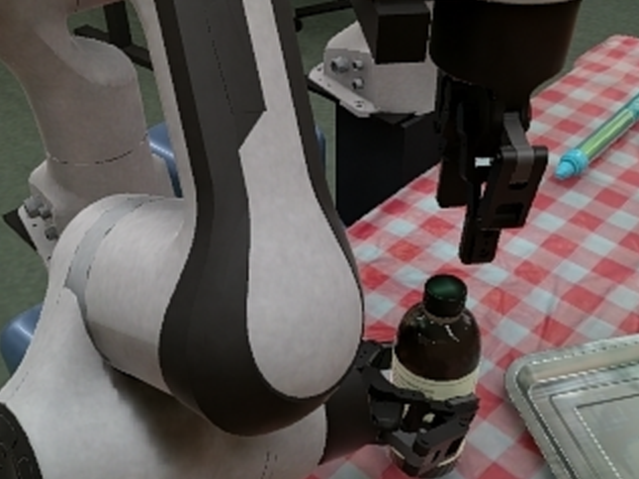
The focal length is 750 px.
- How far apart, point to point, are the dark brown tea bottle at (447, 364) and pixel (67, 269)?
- ~0.281m.
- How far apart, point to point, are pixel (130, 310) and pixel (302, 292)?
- ~0.080m.
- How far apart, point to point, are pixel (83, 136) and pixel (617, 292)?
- ~0.570m.
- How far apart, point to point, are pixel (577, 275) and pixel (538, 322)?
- ~0.089m.
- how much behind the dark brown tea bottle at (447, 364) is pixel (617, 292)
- ~0.267m.
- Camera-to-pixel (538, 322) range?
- ~0.763m.
